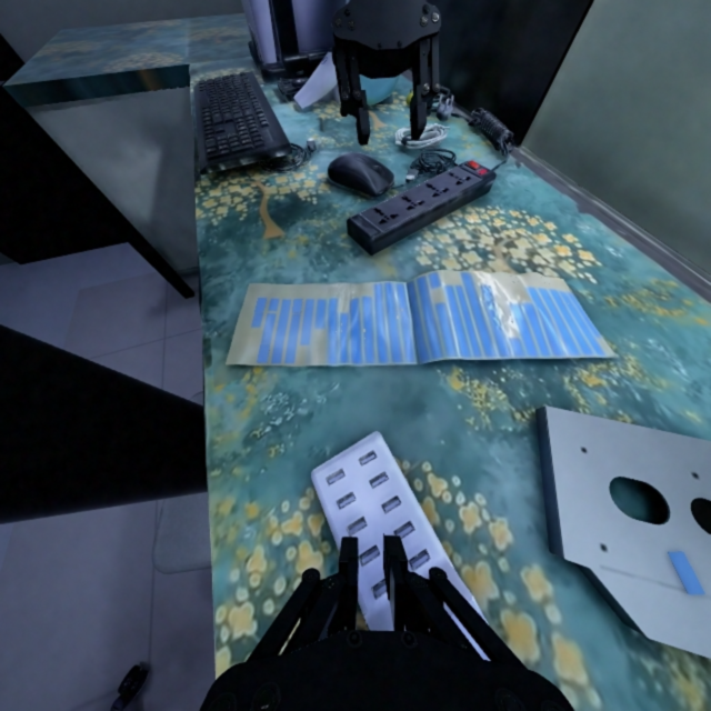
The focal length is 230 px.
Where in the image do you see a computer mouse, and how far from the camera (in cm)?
(368, 178), 32.8 cm

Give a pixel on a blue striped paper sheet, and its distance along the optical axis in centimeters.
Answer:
(323, 332), 23.2 centimeters

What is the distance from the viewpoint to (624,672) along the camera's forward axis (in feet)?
0.424

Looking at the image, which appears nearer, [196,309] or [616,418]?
[616,418]

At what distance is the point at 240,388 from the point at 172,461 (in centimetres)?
13.8

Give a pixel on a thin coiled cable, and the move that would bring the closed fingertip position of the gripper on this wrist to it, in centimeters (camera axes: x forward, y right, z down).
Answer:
[414, 176], offset (23.4, 8.6, -38.7)

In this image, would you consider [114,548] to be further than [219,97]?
Yes

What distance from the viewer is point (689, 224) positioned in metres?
0.266

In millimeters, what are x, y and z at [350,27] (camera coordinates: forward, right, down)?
(180, -4, -262)

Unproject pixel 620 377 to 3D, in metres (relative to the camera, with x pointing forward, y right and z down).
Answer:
(0.209, 0.245, 0.020)

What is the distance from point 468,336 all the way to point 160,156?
1.204 metres

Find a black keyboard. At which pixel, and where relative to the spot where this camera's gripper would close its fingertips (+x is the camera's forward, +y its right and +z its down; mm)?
[226, 140], offset (252, -222, -460)

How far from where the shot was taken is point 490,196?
13.42 inches

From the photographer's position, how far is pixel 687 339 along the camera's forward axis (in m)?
0.226

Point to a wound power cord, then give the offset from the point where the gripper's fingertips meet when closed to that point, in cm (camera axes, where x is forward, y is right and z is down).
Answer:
(488, 130), offset (28.2, 23.0, -50.6)

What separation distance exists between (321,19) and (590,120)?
0.654m

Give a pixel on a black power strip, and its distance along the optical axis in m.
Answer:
(450, 193), 0.298 m

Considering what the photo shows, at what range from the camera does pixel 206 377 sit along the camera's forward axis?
21.5cm

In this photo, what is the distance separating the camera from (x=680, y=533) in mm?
146

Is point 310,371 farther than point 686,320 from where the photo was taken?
No

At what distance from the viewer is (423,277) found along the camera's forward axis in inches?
9.84

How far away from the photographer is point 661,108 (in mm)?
261

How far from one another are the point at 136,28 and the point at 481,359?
172.6cm
